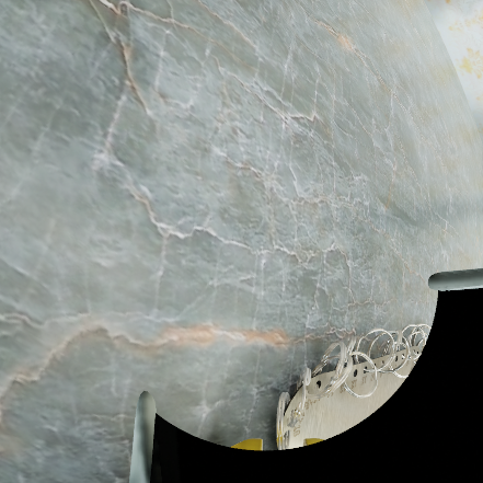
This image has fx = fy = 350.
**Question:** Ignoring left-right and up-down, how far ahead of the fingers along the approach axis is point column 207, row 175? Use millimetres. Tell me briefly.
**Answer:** That'd be 34 millimetres.

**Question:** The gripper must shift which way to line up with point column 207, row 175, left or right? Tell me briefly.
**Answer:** Left.

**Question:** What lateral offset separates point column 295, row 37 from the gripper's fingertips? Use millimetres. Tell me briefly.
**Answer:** 8 millimetres right or so.

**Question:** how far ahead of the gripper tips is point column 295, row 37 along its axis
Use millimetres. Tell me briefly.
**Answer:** Something like 94 millimetres.

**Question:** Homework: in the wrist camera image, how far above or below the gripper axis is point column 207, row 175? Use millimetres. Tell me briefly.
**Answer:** Shift 80 millimetres up to line up.

